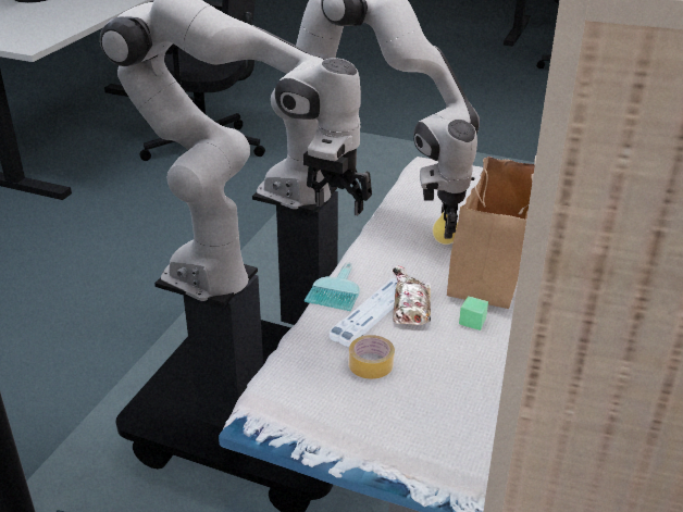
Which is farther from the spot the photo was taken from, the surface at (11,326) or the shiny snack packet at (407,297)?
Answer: The surface at (11,326)
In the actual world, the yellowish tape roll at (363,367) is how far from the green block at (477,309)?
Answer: 0.33 m
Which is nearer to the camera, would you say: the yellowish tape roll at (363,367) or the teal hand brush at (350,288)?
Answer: The yellowish tape roll
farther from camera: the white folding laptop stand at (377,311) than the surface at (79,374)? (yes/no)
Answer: No
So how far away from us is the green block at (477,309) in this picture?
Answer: 1.95 m
